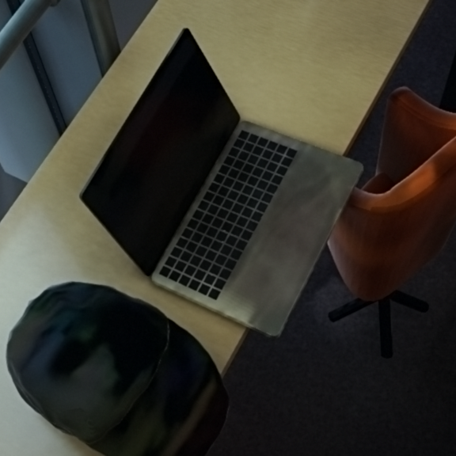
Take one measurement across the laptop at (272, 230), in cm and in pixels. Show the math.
Actual size ≈ 22.3 cm
Edge pixels: (199, 193), (320, 255)
Size in the image = sqrt((320 - 199)^2 + (255 - 193)^2) = 136 px
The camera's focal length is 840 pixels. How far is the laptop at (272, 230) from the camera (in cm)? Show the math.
Depth = focal length * actual size / size in the image = 840 * 22.3 / 136 = 137.7 cm
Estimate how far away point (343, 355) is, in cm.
200.1
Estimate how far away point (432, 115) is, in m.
1.44
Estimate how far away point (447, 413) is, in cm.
190.3
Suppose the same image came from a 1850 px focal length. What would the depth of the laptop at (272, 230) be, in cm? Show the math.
Depth = focal length * actual size / size in the image = 1850 * 22.3 / 136 = 303.3 cm
